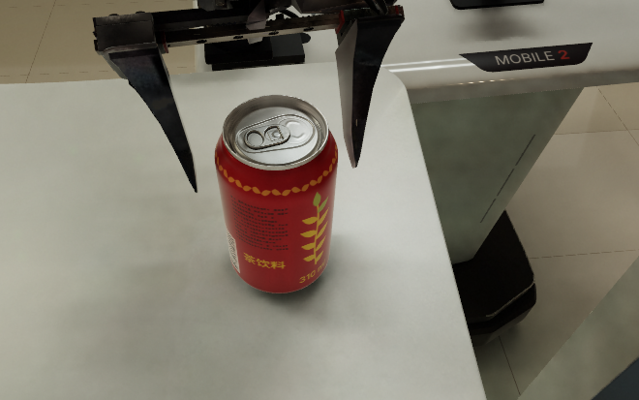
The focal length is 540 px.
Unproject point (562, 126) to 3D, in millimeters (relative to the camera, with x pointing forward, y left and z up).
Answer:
(1643, -728, 220)

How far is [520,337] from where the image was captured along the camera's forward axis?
3.916 ft

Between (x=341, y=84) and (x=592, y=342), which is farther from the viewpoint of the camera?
(x=592, y=342)

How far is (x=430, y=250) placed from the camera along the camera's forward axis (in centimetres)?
37.2

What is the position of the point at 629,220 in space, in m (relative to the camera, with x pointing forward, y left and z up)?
(1.418, -0.797, -0.052)

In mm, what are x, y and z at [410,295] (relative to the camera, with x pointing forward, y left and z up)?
(349, -58, -61)

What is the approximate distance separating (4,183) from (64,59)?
1574 millimetres

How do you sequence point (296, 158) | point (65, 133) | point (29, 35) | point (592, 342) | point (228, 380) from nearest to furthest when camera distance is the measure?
point (296, 158)
point (228, 380)
point (65, 133)
point (592, 342)
point (29, 35)

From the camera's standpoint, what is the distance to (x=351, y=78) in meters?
0.298

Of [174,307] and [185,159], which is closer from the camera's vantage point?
[185,159]

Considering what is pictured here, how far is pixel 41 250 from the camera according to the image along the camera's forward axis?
0.360 m

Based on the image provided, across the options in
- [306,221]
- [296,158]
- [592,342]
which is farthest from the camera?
[592,342]

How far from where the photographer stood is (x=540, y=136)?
0.858 meters

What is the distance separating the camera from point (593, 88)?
69.51 inches

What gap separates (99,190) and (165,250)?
0.256ft

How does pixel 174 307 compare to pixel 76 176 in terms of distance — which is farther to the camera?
pixel 76 176

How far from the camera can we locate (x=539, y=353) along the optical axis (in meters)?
1.172

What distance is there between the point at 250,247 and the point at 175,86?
0.230 m

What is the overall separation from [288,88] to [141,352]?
25.9 centimetres

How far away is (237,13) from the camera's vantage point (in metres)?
0.283

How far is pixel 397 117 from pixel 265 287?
201 millimetres

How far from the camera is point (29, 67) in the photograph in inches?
68.54

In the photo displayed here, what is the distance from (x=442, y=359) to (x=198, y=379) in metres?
0.142
